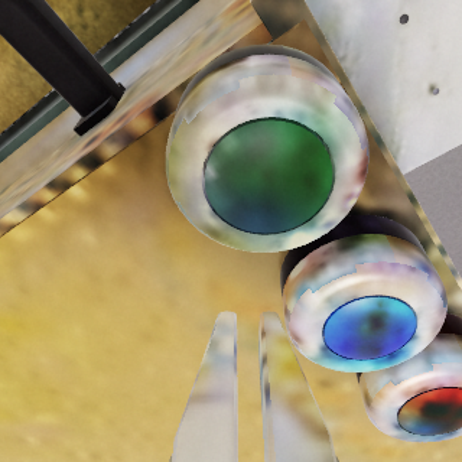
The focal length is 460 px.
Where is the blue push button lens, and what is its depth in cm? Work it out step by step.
Location: (360, 321)
Edges: (326, 341), (412, 313)
Span in the image = √((412 - 326)² + (341 - 313)²) = 90 px
Actual span ≈ 3.8 cm
Depth = focal length × actual span / span in the image = 460 × 3.8 / 90 = 19.4 cm
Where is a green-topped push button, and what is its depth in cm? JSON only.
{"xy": [236, 97], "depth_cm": 13.8}
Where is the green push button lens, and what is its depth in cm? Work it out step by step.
Location: (269, 194)
Edges: (205, 175), (331, 175)
Span in the image = 331 - 205 = 126 px
Actual span ≈ 4.2 cm
Depth = focal length × actual span / span in the image = 460 × 4.2 / 126 = 15.3 cm
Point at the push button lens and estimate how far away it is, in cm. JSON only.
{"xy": [429, 413], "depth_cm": 22.9}
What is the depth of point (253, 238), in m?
0.167
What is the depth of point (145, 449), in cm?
32.4
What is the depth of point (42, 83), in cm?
38.2
